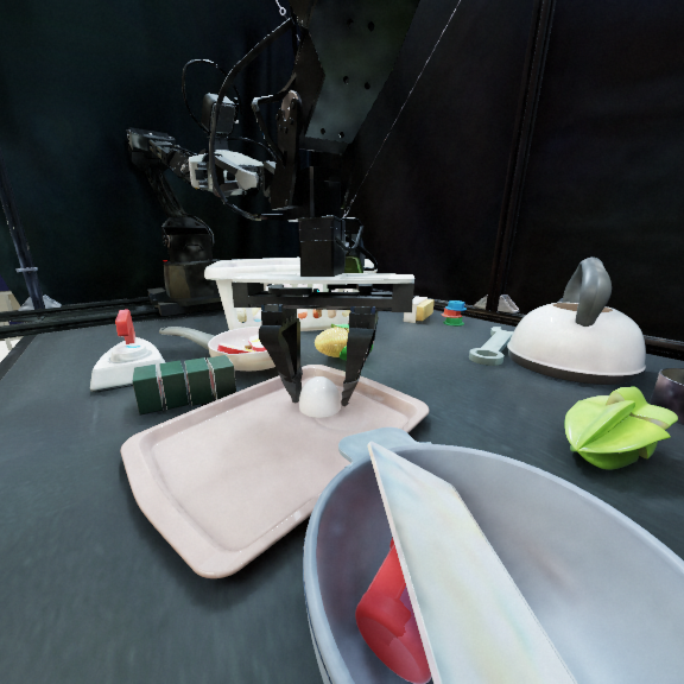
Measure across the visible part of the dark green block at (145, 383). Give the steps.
Actual size ≈ 4.7 cm
Edges: (142, 365), (152, 411)
Apparent size = √((152 - 142)² + (411 - 365)²) = 47 px
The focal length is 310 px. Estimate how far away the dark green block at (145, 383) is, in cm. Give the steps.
Distance from the camera = focal length × actual size / apparent size = 310 × 4.7 / 47 = 31.0 cm
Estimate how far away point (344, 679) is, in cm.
7.5
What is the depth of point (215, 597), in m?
0.142
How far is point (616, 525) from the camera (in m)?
0.113
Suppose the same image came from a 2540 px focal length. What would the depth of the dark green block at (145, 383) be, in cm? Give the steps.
Distance from the camera = focal length × actual size / apparent size = 2540 × 4.7 / 47 = 254.0 cm
